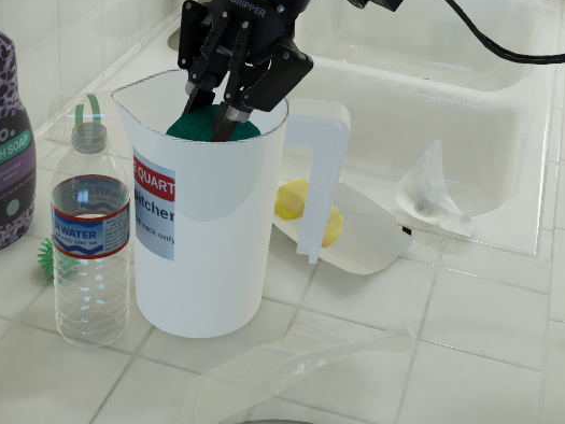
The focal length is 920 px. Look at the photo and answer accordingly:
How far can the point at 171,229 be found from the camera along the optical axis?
747 millimetres

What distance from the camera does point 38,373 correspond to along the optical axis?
0.768 metres

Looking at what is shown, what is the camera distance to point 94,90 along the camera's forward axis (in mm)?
1167

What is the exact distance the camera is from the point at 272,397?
768 millimetres

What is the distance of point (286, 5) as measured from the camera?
69.7 centimetres

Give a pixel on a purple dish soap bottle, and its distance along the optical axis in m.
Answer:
(5, 149), 0.844 m

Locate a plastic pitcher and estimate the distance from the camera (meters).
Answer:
(193, 263), 0.763 meters

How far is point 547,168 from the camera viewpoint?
1107mm

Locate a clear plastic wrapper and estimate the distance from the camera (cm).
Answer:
(296, 353), 80.2 cm

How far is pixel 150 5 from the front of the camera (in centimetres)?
128.4

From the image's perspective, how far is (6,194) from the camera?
868mm
